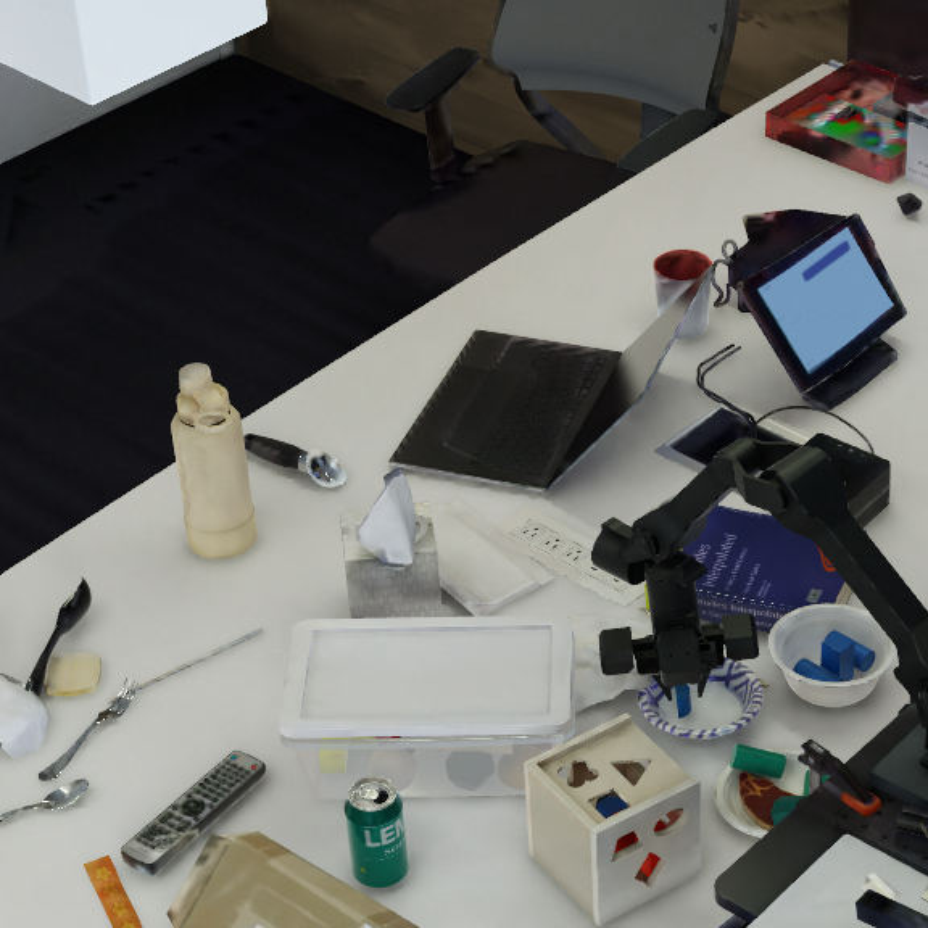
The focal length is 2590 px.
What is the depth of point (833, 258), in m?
3.668
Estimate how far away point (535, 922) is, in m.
2.851
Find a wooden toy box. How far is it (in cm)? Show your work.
Location: (574, 814)
Opposite edges: (573, 739), (655, 895)
Apparent size = sqrt((655 - 573)^2 + (895 - 739)^2) = 176 px
Physical size ≈ 19.5 cm
Distance = focal length * physical size / apparent size = 2590 * 19.5 / 176 = 287.0 cm
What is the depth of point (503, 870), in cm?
291.6
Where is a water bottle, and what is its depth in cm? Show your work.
Location: (197, 430)
Opposite edges: (197, 362), (225, 558)
Apparent size = sqrt((225 - 197)^2 + (558 - 362)^2) = 198 px
Physical size ≈ 26.9 cm
Distance = focal length * physical size / apparent size = 2590 * 26.9 / 198 = 351.9 cm
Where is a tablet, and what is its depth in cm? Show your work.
Location: (819, 311)
Opposite edges: (796, 249), (874, 378)
Apparent size = sqrt((874 - 796)^2 + (378 - 249)^2) = 151 px
Physical size ≈ 21.8 cm
Distance = focal length * physical size / apparent size = 2590 * 21.8 / 151 = 373.9 cm
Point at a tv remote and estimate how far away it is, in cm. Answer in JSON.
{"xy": [171, 830], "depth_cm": 294.7}
